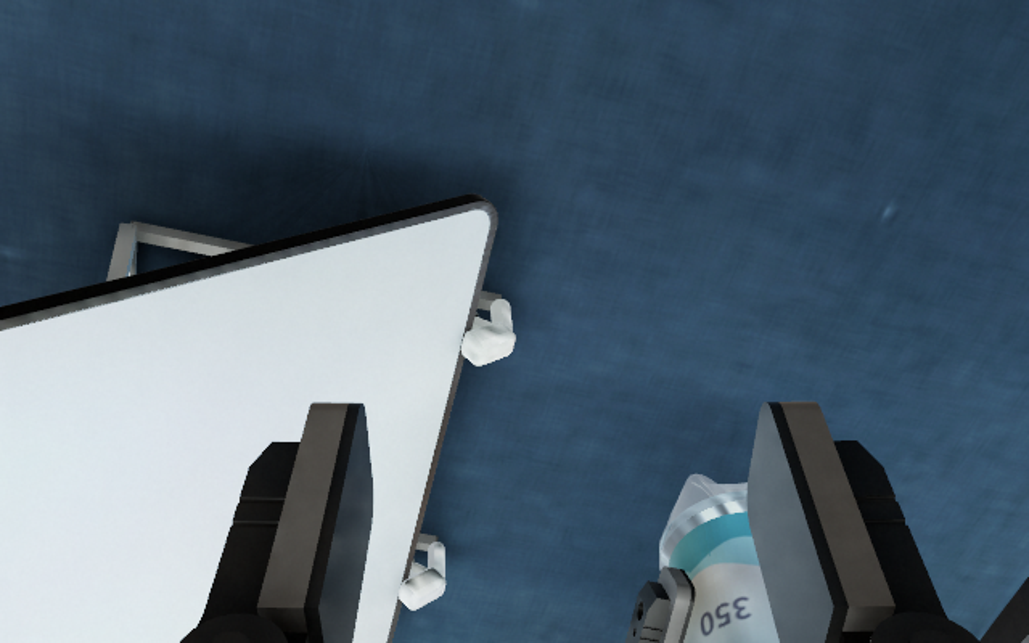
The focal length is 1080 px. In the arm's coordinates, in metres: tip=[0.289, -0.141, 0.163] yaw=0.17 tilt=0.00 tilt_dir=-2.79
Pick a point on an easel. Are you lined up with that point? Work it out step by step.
Easel: at (129, 238)
Spot straight below the gripper: above the picture
Gap right in the picture: about -0.152 m
Gap up in the picture: about -0.107 m
Picture right, in the arm's axes = (cos(yaw), sin(yaw)) = (cos(0.17), sin(0.17)) = (0.986, 0.169)
Picture up, in the arm's axes = (-sin(yaw), cos(yaw)) = (-0.169, 0.986)
Move = gap right * picture right + gap up * picture up = -0.152 * (0.986, 0.169) + (-0.107) * (-0.169, 0.986) = (-0.132, -0.131) m
New position = tip + move = (0.289, -0.141) + (-0.132, -0.131) = (0.157, -0.272) m
Distance to move = sqrt((-0.132)^2 + (-0.131)^2) = 0.186 m
Lined up (within 0.02 m)? 0.186 >= 0.02, so no
